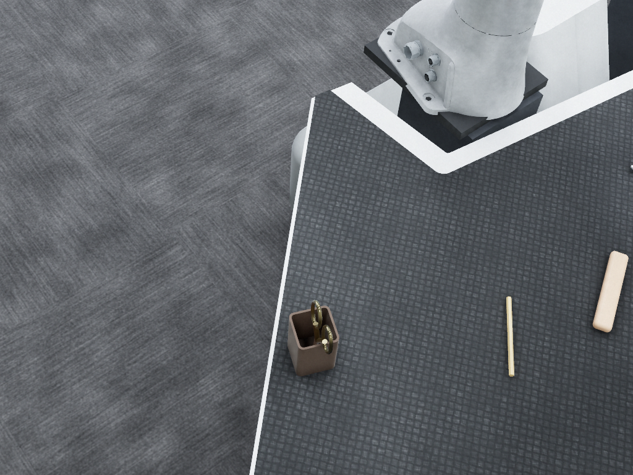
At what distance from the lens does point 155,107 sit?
220.7cm

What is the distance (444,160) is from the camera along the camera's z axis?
3.929 ft

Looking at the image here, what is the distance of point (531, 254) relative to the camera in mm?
1119

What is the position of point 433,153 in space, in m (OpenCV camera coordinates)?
(0.157, -0.113, 1.204)

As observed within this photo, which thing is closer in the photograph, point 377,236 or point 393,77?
point 377,236

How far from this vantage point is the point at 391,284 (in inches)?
42.64

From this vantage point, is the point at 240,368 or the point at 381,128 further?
the point at 240,368

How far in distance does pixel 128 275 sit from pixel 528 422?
1.15m

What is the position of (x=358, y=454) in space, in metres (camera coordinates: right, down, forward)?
(0.045, 0.232, 0.963)

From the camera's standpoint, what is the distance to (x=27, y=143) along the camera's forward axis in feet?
6.97

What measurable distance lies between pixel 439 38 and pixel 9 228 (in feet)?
3.90

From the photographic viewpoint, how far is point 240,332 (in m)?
1.88

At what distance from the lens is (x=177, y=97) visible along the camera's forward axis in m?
2.23

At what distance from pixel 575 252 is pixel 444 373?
0.25m

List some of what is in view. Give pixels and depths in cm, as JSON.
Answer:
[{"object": "thin yellow stick", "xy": [509, 334], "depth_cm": 104.6}, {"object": "scissors", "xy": [322, 341], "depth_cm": 94.6}, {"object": "tan rectangular bar", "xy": [614, 266], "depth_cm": 110.0}]

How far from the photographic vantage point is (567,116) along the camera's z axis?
4.112ft

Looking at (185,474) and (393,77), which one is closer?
(393,77)

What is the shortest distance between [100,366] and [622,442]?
1.13m
